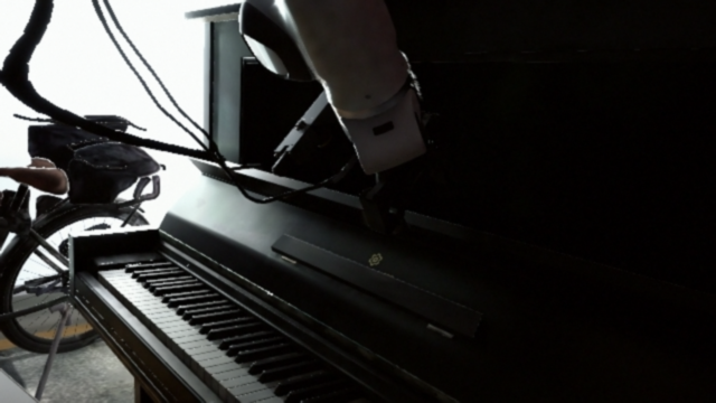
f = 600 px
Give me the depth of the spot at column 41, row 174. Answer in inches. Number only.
81.8
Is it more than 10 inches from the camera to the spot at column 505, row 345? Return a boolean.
True
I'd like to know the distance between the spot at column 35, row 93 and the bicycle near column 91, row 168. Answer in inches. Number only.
68.2
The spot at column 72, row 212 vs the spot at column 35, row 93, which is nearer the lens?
spot at column 35, row 93
